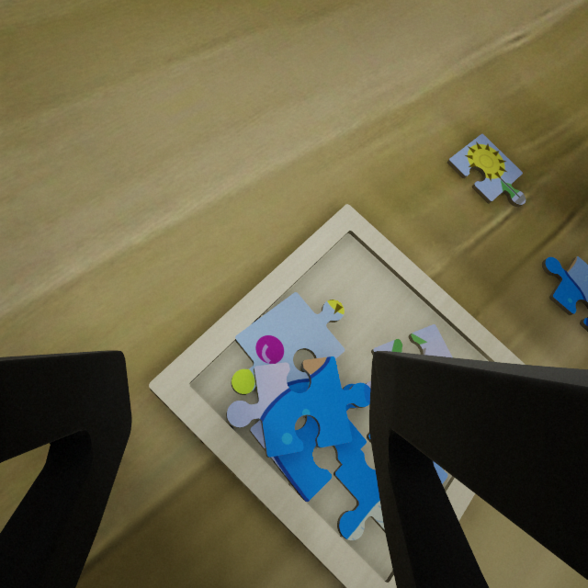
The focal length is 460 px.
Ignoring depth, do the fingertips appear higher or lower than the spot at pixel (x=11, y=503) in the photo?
Higher.
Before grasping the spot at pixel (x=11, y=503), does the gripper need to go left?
Yes.
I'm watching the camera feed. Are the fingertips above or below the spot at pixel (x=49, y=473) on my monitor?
Above.
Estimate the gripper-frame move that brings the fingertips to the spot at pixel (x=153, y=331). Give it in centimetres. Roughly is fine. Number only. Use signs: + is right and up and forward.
(-4, -2, 8)
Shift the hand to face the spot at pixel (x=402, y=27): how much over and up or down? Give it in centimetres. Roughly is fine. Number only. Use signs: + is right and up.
(7, 11)
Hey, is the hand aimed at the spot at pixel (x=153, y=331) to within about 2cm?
No.
